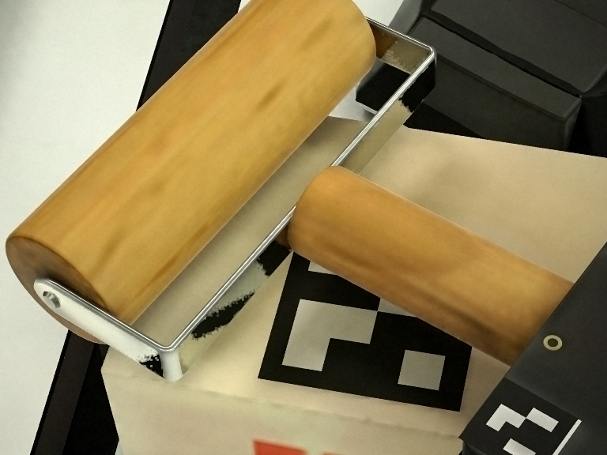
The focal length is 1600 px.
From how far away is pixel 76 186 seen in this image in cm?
41.4

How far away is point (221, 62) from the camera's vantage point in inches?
17.20

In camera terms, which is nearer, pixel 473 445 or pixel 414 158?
pixel 473 445

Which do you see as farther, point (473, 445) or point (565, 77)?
point (565, 77)

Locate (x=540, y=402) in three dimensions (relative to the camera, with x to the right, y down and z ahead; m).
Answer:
(0.054, 0.040, 0.362)

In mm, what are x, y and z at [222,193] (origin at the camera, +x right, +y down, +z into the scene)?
(-22, -9, 426)

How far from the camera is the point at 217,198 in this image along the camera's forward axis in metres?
0.425

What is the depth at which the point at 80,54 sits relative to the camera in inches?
22.34

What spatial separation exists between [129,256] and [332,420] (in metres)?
0.068

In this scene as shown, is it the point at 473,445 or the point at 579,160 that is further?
the point at 579,160

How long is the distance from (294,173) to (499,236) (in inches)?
2.47

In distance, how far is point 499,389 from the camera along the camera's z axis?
14.37 inches

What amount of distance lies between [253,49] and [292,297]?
0.227 ft

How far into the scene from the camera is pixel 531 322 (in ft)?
1.274

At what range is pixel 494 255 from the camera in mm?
399

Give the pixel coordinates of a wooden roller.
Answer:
[262,111]

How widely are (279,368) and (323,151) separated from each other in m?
0.076

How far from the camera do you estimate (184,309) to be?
1.430 feet
